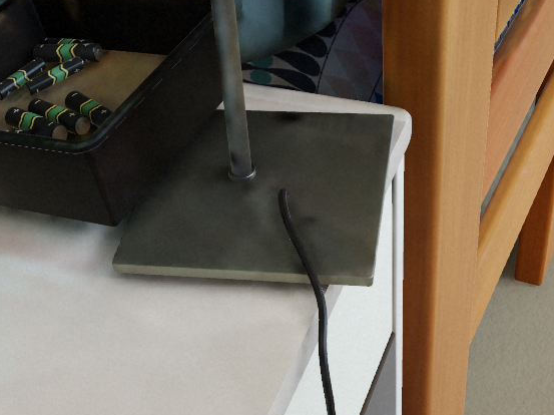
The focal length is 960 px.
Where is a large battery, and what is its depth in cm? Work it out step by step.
Pixel: (64, 51)
Edge pixels: (34, 54), (102, 52)
Apparent span = √((102 − 34)² + (54 − 52)²) = 68 px
Real span ≈ 5.0 cm
Depth = focal length × real span / apparent span = 960 × 5.0 / 68 = 70.6 cm
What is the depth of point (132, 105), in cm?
53.9
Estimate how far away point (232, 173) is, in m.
0.594
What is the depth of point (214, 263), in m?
0.543
